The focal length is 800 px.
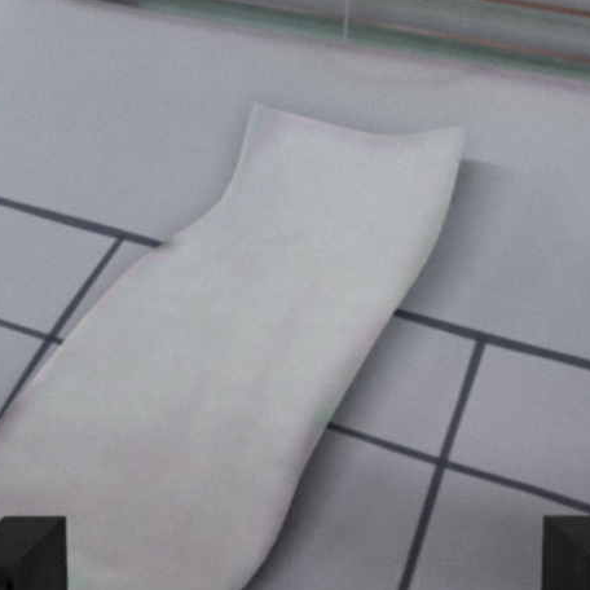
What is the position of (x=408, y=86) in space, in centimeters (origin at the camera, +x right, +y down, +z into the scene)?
(5.1, -9.3, 36.6)

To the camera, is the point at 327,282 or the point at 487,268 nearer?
the point at 327,282

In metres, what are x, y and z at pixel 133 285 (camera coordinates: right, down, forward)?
(-0.057, -0.003, 0.284)

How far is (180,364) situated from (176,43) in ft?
0.612

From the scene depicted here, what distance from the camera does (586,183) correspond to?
0.328 m

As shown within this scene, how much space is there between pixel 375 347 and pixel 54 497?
4.56 inches

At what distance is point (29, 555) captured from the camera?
8.7 centimetres

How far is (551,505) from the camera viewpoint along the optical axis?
23.9 centimetres

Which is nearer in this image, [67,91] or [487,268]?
[487,268]

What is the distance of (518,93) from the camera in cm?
36.3

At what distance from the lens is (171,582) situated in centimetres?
21.8

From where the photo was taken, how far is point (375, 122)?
350 millimetres

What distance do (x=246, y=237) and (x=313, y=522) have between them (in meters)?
0.112

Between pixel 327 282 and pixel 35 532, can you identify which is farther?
pixel 327 282

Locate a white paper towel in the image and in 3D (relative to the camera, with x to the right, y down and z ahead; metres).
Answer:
[161, 502], at (-0.040, 0.062, 0.233)

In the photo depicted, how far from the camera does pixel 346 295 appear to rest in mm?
260

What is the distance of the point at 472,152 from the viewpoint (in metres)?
0.339

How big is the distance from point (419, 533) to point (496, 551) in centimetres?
2.3
